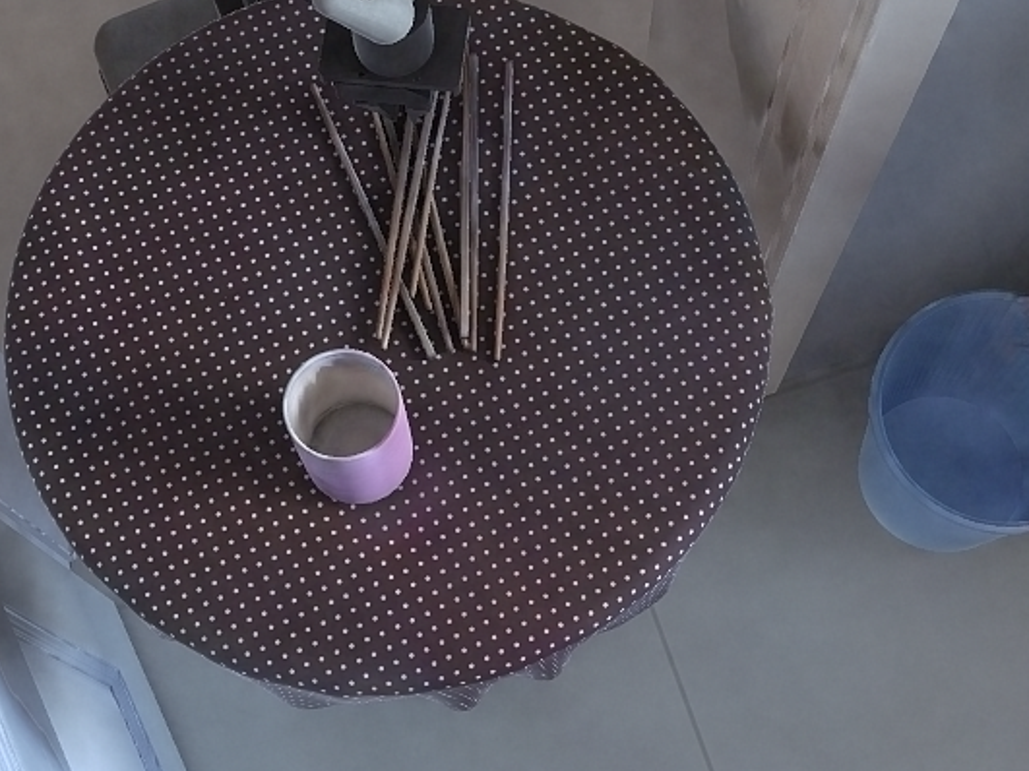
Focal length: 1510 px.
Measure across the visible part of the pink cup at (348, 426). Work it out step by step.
True size: about 7.9 cm
Opposite edges: (294, 444), (404, 408)
Apparent size = sqrt((404 - 294)^2 + (444 - 408)^2) = 116 px
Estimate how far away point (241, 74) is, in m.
1.24
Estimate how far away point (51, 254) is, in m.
1.20
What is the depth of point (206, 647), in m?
1.11
